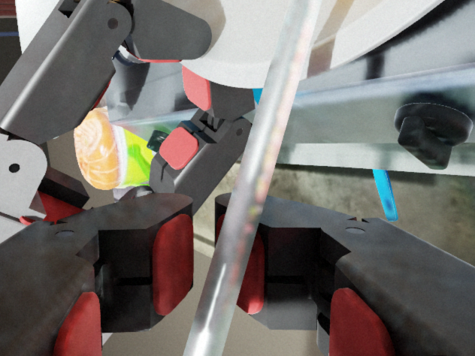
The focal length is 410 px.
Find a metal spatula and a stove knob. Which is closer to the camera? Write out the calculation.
Metal spatula: pixel (234, 223), depth ≈ 13.6 cm
Stove knob: pixel (429, 126), depth ≈ 25.7 cm
Depths: 13.6 < 25.7
Answer: metal spatula
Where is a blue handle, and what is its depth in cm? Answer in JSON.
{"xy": [385, 191], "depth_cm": 59.5}
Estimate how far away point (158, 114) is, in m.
0.546
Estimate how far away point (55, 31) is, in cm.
21.4
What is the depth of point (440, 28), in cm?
21.5
